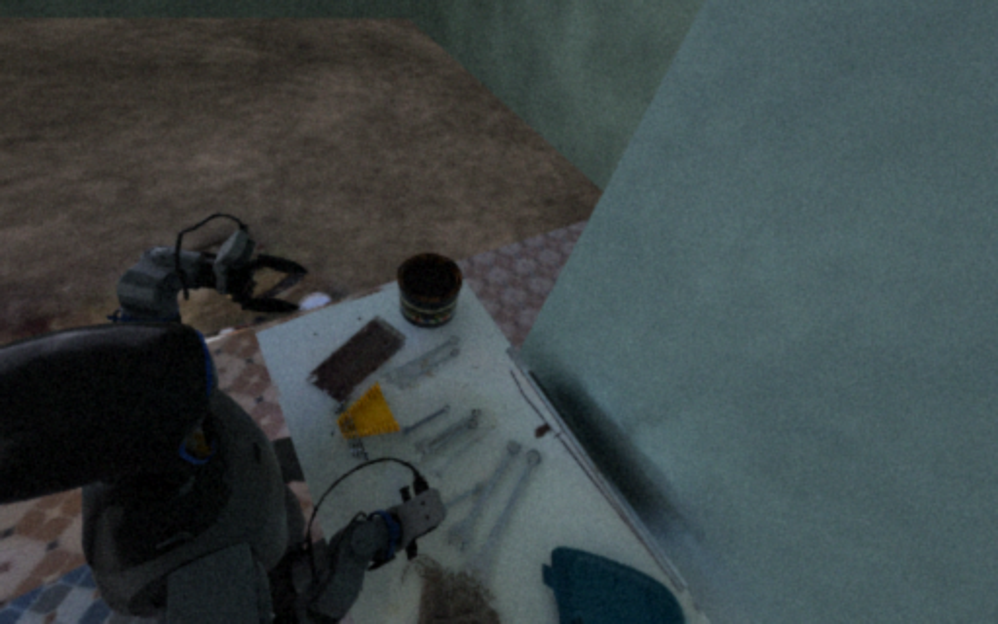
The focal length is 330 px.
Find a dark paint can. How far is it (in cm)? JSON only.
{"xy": [427, 295], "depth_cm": 78.0}
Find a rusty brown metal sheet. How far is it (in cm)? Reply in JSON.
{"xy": [379, 348], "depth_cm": 78.2}
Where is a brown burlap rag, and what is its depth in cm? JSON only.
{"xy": [437, 599], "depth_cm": 54.2}
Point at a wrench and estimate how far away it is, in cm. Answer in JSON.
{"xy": [484, 554], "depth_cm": 59.4}
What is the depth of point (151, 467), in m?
0.241
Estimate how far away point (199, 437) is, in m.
0.273
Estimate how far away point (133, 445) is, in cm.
21.9
